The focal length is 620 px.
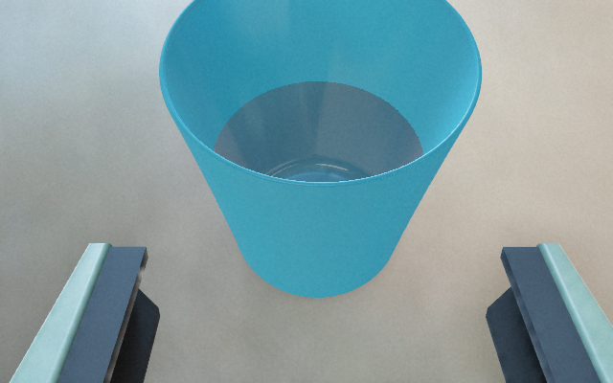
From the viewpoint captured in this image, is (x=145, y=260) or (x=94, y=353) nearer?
(x=94, y=353)

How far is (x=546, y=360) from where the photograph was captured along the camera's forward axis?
106 mm

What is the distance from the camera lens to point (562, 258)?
0.125 meters

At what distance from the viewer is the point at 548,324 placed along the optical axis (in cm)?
11.2

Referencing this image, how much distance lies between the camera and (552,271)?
0.123 metres

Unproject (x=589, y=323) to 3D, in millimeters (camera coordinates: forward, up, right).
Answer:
(111, -24, 51)

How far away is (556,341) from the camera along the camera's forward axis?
4.28 inches

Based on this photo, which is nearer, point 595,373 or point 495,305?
point 595,373

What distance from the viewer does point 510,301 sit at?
134mm

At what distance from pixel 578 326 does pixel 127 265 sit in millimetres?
87

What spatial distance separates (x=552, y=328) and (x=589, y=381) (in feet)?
0.038

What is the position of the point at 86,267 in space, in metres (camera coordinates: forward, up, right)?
(0.123, -0.015, -0.044)

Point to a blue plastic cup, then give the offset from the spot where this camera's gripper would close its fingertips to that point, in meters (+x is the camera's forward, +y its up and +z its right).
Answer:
[326, 101], offset (0.053, 0.041, 0.003)

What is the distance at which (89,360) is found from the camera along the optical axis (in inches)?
4.15

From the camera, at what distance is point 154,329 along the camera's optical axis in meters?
0.137

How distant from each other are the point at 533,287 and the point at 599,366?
2.0 cm
